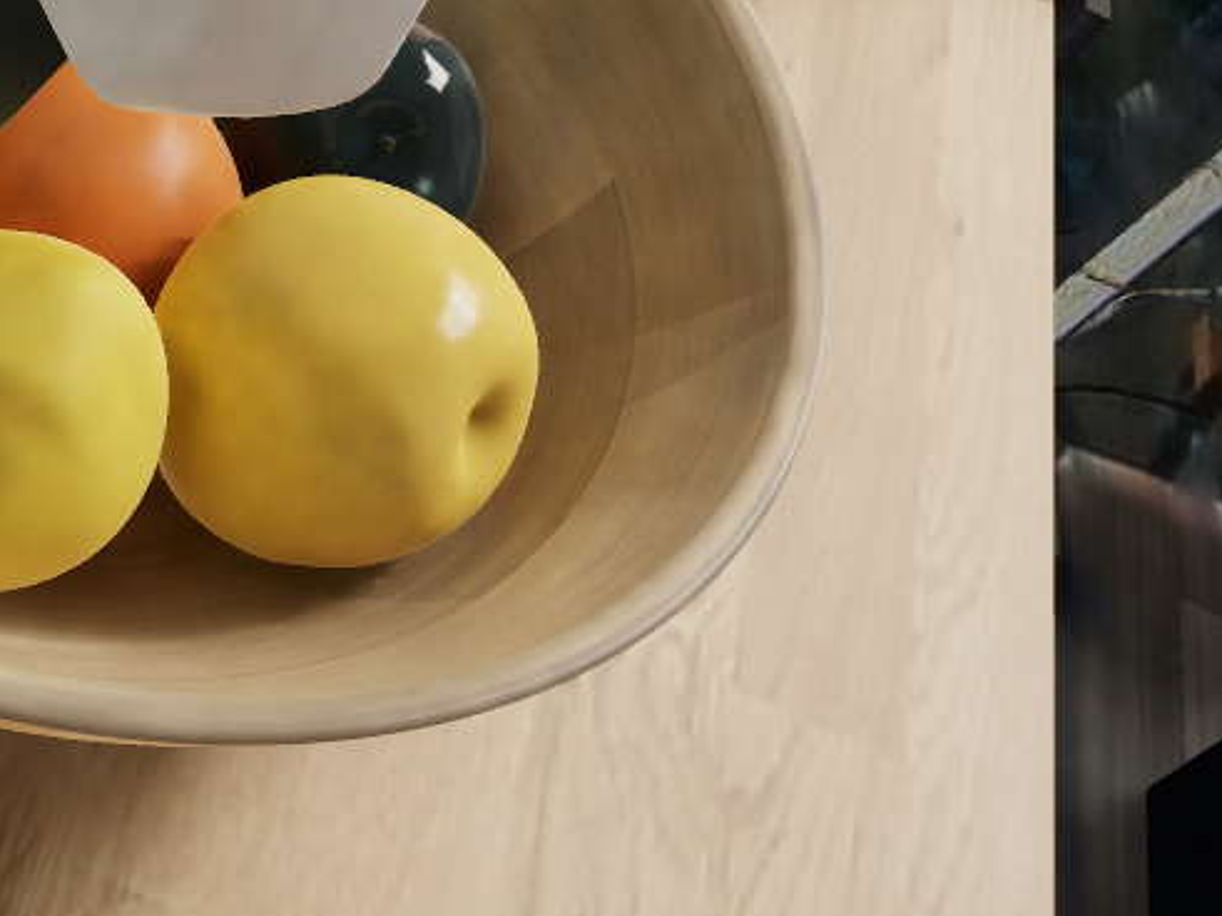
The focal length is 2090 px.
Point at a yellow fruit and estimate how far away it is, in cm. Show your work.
Position in the image: (389, 389)
Edge pixels: (344, 176), (344, 567)
Span in pixels = 567 - 176 = 391 px
Actual span ≈ 7.6 cm
Distance = focal length · actual span / span in pixels = 2090 · 7.6 / 391 = 40.6 cm
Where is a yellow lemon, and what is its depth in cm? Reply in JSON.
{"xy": [48, 429], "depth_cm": 35.7}
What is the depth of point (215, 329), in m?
0.392
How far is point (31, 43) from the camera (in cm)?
27.4
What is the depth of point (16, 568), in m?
0.376
